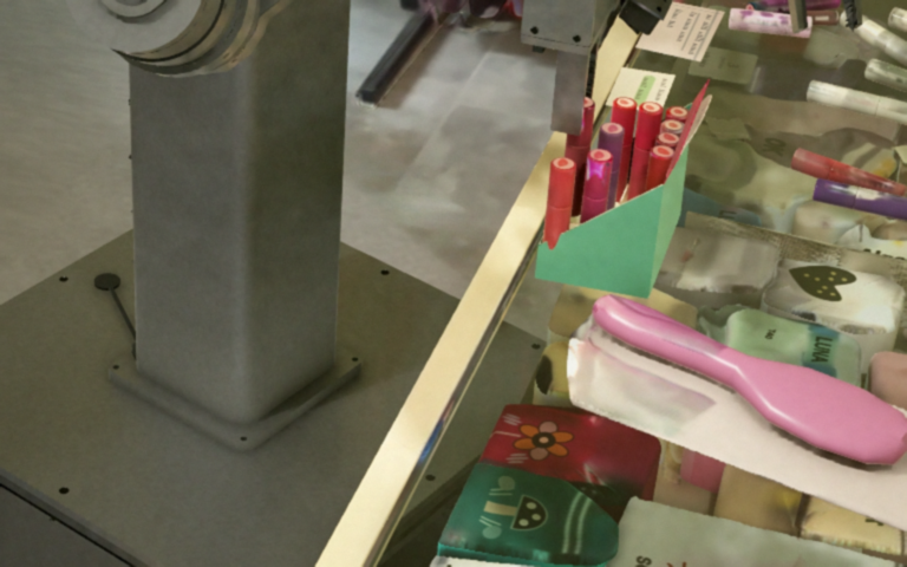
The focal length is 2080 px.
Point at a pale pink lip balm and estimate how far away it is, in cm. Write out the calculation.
Position in the image: (745, 24)
Edges: (729, 18), (787, 24)
Size in the image = √((787 - 729)² + (24 - 18)²) = 58 px
Physical size ≈ 4.8 cm
Depth = focal length × physical size / size in the image = 2080 × 4.8 / 58 = 172.1 cm
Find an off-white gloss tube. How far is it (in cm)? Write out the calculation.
Position in the image: (827, 95)
Edges: (807, 89), (877, 106)
Size in the image = √((877 - 807)² + (106 - 89)²) = 72 px
Physical size ≈ 5.5 cm
Depth = focal length × physical size / size in the image = 2080 × 5.5 / 72 = 158.9 cm
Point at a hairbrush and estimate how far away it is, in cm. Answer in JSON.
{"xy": [687, 402], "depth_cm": 130.0}
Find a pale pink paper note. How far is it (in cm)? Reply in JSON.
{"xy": [696, 33], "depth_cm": 171.5}
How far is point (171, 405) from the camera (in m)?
2.032
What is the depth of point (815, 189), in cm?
150.4
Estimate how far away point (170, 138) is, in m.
1.884
